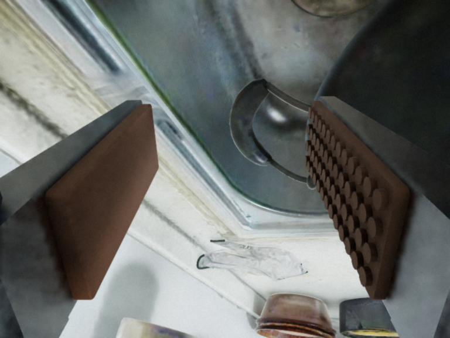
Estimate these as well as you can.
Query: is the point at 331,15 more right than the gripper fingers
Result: yes
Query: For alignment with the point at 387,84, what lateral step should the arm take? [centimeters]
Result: 7.9 centimeters to the right
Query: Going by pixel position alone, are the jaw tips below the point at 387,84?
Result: yes
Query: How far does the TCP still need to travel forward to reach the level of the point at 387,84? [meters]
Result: 0.080 meters
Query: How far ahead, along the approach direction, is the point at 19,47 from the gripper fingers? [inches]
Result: 6.0 inches
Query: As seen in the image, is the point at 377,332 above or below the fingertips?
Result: below
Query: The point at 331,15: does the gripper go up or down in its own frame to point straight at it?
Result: up
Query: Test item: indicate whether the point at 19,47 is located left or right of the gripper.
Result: left
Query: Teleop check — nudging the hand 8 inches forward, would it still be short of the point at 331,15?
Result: yes
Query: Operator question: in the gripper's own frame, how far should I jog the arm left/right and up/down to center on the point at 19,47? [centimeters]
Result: 15.2 centimeters to the left / 1.2 centimeters up
